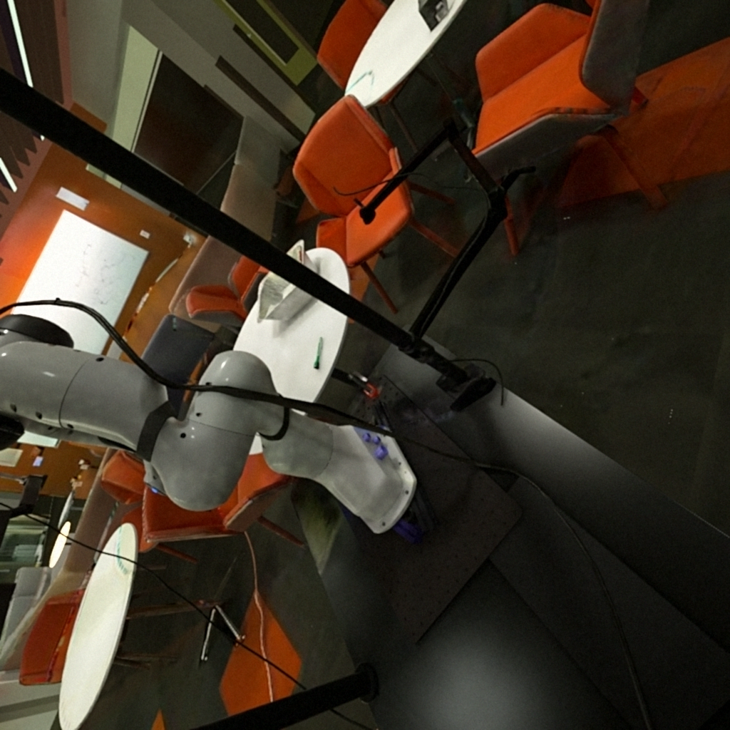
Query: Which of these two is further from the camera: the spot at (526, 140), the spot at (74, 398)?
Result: spot at (526, 140)
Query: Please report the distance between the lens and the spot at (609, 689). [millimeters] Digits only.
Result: 407
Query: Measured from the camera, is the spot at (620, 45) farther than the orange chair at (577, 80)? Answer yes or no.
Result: No.
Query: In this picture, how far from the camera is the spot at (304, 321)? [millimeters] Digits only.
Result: 1343
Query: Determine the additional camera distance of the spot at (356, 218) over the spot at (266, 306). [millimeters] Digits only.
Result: 454
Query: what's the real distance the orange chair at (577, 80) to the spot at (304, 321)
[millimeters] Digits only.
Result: 1250
